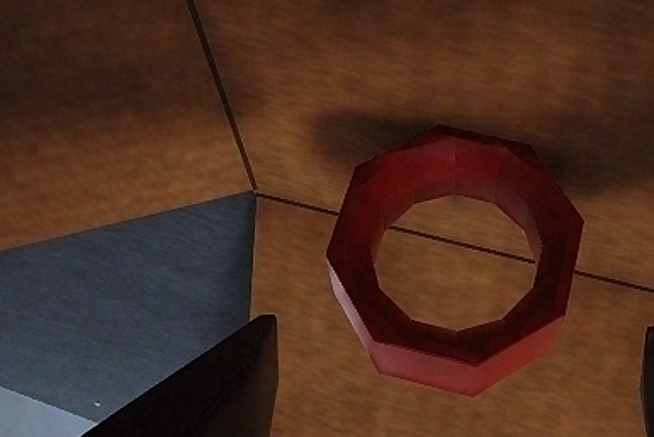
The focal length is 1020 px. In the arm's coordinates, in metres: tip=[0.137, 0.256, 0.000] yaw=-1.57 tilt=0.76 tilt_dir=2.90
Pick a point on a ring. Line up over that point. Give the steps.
Ring: at (473, 155)
Where the gripper would land: (467, 328)
Error right in the picture ≈ -0.005 m
Error up in the picture ≈ 0.002 m
Picture right, in the arm's axes = (cos(yaw), sin(yaw)) = (cos(-1.57), sin(-1.57)) = (0.001, -1.000)
Picture up, in the arm's axes = (-sin(yaw), cos(yaw)) = (1.000, 0.001)
Move = error right × picture right + error up × picture up = -0.005 × (0.001, -1.000) + 0.002 × (1.000, 0.001) = (0.002, 0.005) m
New position = tip + move = (0.137, 0.256) + (0.002, 0.005) = (0.139, 0.261) m
Distance to move = √(0.002² + 0.005²) = 0.005 m
Lined up already (within 0.02 m)? 0.005 < 0.02, so yes
